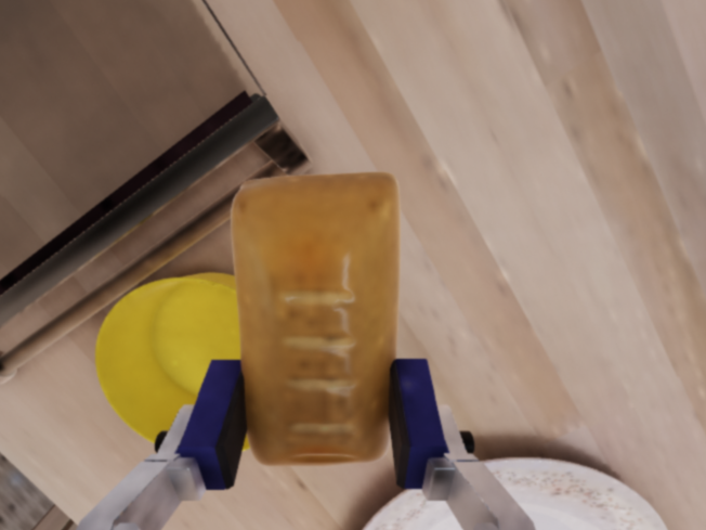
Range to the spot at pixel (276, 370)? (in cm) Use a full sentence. The estimated depth of the spot at pixel (276, 370) from the camera is 11.0 cm.
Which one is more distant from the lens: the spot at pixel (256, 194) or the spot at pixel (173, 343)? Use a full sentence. Of the spot at pixel (256, 194) and the spot at pixel (173, 343), the camera is farther from the spot at pixel (173, 343).
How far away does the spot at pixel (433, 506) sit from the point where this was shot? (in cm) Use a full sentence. The spot at pixel (433, 506) sits 28.1 cm from the camera.
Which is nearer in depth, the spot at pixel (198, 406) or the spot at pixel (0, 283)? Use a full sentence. Of the spot at pixel (0, 283) and the spot at pixel (198, 406), the one nearer the lens is the spot at pixel (198, 406).
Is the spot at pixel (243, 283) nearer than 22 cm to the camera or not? yes
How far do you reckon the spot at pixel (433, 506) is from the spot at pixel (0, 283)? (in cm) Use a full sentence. The spot at pixel (433, 506) and the spot at pixel (0, 283) sit about 31.5 cm from each other.
